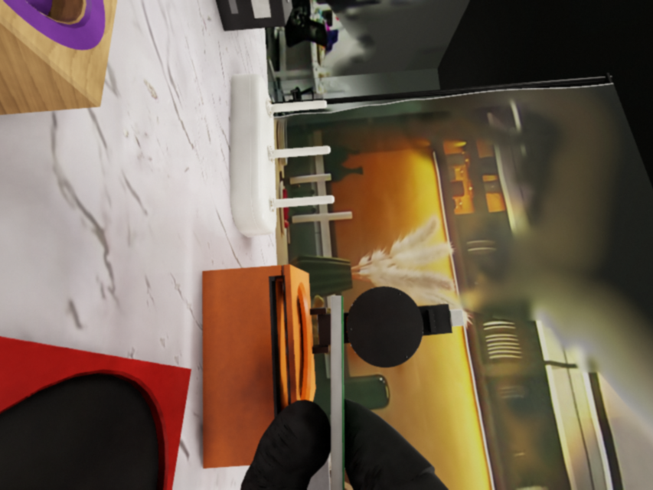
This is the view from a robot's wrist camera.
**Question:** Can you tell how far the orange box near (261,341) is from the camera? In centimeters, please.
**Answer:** 23.6 centimeters

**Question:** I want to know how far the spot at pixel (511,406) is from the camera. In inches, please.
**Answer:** 28.3 inches

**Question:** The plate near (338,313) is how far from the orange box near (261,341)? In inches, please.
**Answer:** 6.6 inches

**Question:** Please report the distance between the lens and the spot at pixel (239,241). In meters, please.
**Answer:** 0.356 meters

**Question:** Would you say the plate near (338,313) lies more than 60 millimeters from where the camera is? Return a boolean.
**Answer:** true

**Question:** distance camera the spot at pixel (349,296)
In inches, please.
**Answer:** 31.7 inches

